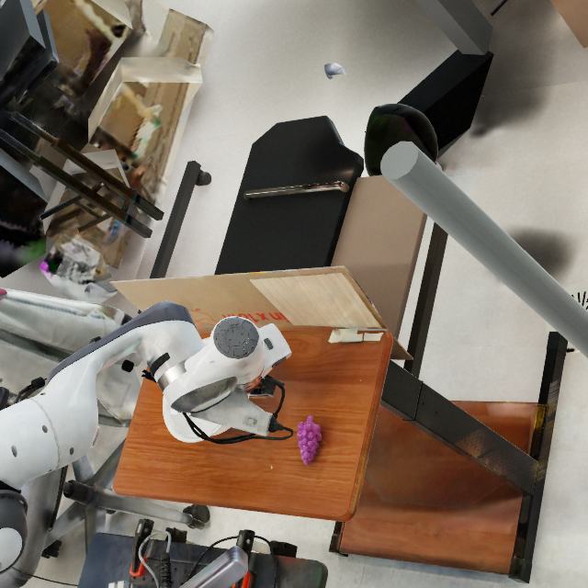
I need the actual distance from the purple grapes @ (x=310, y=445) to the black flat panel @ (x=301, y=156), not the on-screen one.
The distance is about 0.78 metres.
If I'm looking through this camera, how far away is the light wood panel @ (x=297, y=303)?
2.05 metres, roughly.
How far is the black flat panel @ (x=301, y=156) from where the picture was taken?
Estimated at 2.48 metres.
